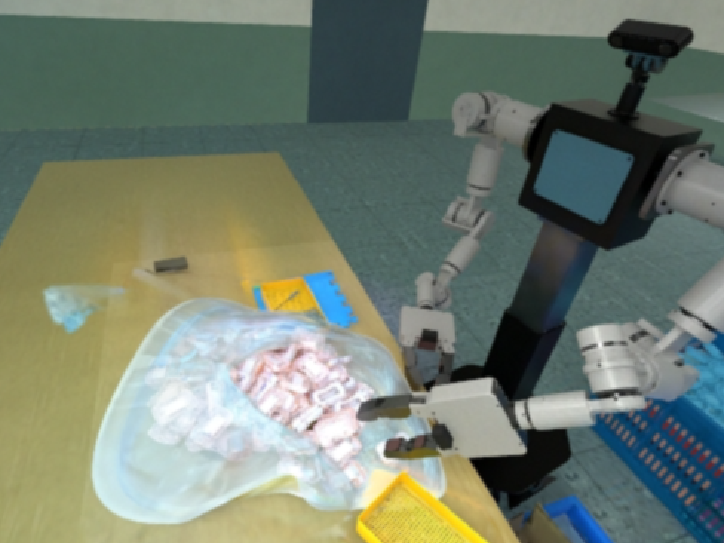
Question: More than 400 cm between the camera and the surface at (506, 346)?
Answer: no

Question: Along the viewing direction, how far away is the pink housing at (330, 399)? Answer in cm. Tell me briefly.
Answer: Around 106.0 cm.

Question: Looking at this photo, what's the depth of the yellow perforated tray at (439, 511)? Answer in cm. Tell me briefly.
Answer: It's 89.0 cm away.

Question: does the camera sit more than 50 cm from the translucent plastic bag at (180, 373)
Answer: yes

